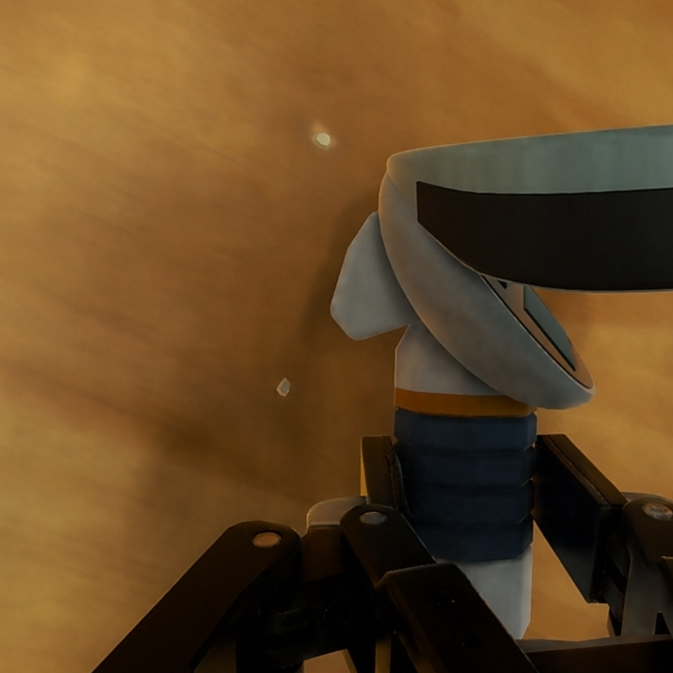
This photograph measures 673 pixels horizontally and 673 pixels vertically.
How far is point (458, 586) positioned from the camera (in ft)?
0.310

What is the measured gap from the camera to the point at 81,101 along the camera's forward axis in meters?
0.182

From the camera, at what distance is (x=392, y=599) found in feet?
0.308

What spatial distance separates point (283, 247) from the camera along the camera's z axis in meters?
0.199

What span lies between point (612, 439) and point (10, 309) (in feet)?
0.616

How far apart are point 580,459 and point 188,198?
0.391ft

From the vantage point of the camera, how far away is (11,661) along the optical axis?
0.567ft

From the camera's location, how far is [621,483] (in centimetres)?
23.5

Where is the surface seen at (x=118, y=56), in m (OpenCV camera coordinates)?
(-0.056, -0.072, 0.186)

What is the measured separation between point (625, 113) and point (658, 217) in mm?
153

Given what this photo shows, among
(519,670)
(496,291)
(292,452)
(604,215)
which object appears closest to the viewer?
(519,670)

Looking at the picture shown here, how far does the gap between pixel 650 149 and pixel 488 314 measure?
1.49 inches

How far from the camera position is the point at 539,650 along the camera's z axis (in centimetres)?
9.2

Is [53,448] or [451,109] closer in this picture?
[53,448]

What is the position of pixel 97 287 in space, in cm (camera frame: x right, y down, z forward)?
(-6.1, -1.2, 18.2)

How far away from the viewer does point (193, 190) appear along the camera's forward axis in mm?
191

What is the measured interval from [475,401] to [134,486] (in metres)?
0.093

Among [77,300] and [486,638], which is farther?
[77,300]

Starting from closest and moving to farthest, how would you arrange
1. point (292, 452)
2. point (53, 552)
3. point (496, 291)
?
point (496, 291)
point (53, 552)
point (292, 452)

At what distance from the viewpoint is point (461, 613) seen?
0.089m

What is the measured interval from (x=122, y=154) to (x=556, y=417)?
15.2 cm

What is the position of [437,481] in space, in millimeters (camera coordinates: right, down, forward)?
(22, 32, 153)

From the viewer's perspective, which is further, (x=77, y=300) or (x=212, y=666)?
(x=77, y=300)
